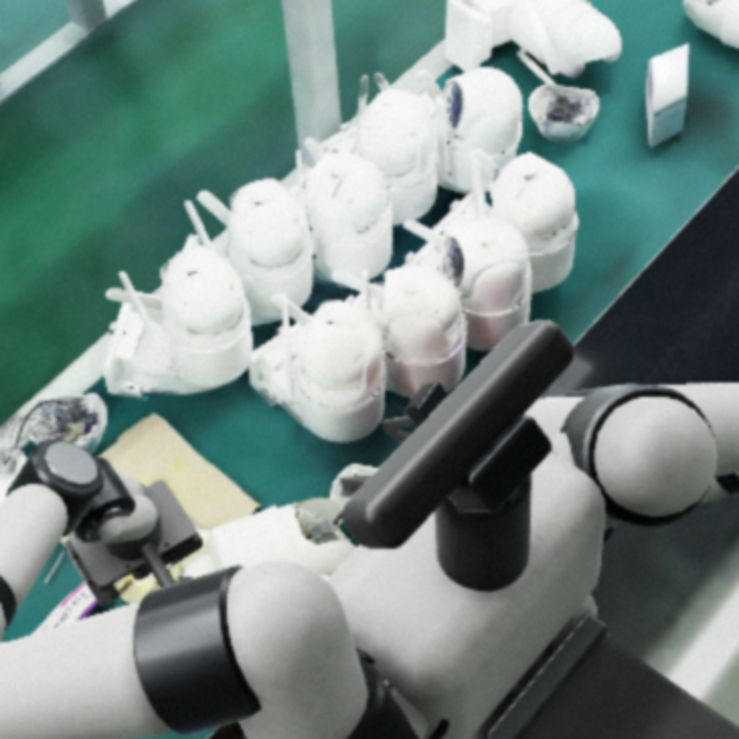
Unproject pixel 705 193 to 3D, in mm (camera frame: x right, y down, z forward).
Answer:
(415, -217, 1986)

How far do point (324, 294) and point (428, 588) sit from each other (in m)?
0.93

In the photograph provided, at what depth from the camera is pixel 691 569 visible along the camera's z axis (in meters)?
2.54

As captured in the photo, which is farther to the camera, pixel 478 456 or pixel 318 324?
pixel 318 324

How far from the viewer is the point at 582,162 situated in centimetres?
202.9

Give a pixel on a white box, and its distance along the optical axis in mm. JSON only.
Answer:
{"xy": [661, 110], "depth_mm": 1988}

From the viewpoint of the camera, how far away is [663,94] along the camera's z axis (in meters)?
2.00

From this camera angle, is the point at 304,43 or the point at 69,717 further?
the point at 304,43

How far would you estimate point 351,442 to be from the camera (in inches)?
70.67

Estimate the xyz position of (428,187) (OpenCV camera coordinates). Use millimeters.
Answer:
(69, -215, 1896)

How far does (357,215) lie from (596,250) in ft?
1.08

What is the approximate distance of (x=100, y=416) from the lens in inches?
71.35

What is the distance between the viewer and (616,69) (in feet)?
6.98

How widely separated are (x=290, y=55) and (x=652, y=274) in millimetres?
1181

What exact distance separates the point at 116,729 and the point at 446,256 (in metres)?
0.89

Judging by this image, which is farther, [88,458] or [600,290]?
[600,290]

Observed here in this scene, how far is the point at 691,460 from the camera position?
1051 mm

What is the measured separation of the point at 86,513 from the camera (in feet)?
4.39
